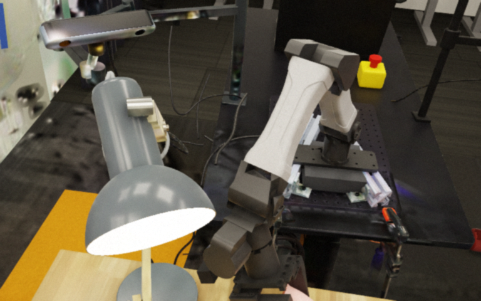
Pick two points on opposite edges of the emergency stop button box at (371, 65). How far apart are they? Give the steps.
True size ≈ 10.2 cm
Edge pixels: (371, 54), (371, 87)
Apparent size = 87 − 54 = 33 px
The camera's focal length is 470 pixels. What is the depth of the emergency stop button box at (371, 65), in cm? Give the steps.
Depth = focal length × true size ÷ apparent size = 470 × 10.2 ÷ 33 = 145.3 cm
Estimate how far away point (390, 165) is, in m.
1.198
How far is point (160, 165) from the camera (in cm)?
48.1
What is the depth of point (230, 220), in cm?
70.8
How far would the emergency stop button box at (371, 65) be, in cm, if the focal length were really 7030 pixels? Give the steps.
Depth = focal length × true size ÷ apparent size = 7030 × 10.2 ÷ 33 = 2172.9 cm
